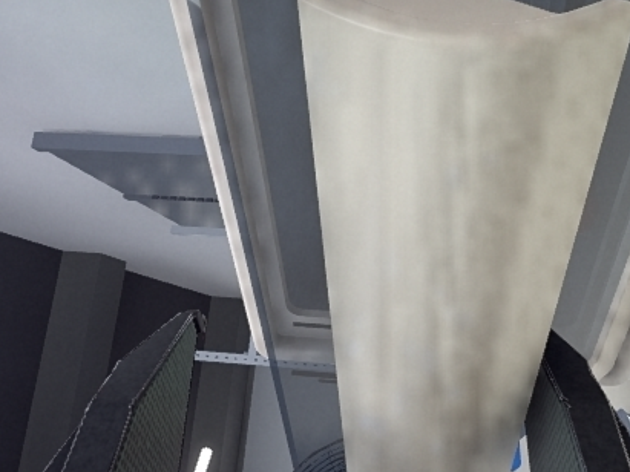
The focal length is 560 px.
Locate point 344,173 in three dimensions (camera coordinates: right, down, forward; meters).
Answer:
(0.004, -0.008, 0.072)

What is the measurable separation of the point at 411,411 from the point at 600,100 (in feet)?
0.187

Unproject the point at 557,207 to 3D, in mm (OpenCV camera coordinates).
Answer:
(30, -4, 68)

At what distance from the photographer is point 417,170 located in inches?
2.41

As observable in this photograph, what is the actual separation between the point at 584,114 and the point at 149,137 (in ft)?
4.730

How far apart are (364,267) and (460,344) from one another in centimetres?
1.8

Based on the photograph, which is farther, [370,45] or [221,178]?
[221,178]

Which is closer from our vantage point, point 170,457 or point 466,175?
point 466,175

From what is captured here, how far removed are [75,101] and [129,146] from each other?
0.561 feet

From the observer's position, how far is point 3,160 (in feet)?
5.906

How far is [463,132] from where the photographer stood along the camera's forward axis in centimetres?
5.6

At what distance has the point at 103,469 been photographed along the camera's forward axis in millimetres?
86

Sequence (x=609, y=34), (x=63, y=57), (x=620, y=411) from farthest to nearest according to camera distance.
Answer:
(x=63, y=57)
(x=620, y=411)
(x=609, y=34)

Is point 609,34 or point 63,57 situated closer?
point 609,34

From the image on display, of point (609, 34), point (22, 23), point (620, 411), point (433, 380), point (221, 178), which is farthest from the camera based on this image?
point (22, 23)

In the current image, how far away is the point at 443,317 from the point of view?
0.246 feet

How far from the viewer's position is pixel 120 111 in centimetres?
130.5

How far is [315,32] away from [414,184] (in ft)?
0.067

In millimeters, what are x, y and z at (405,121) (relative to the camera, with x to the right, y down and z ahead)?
(10, -12, 58)

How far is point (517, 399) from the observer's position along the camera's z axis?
96 millimetres

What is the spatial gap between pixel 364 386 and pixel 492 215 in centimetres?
4.8

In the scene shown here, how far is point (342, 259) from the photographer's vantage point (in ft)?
0.274

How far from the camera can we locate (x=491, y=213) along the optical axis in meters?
0.063
